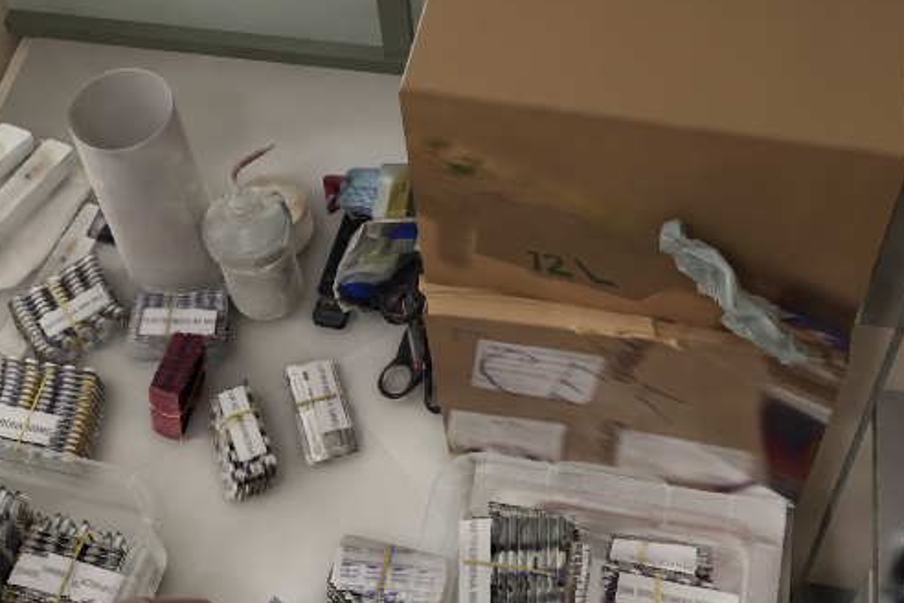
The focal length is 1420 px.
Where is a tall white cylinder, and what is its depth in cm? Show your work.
Position in the image: (153, 214)
Endpoints: (99, 204), (198, 164)
Apparent size = sqrt((198 - 99)^2 + (204 - 164)^2) = 107 px
Physical size ≈ 9.2 cm
Depth = focal length * physical size / apparent size = 1420 * 9.2 / 107 = 122.1 cm
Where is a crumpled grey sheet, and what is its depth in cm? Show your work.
Position in the image: (721, 280)
Endpoints: (660, 233), (803, 363)
Apparent size = sqrt((803 - 660)^2 + (363 - 233)^2) = 193 px
Physical size ≈ 11.8 cm
Depth = focal length * physical size / apparent size = 1420 * 11.8 / 193 = 86.8 cm
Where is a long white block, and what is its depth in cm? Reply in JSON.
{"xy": [24, 186], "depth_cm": 135.9}
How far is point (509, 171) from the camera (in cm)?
89.9
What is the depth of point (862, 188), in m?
0.832
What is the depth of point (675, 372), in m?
1.029
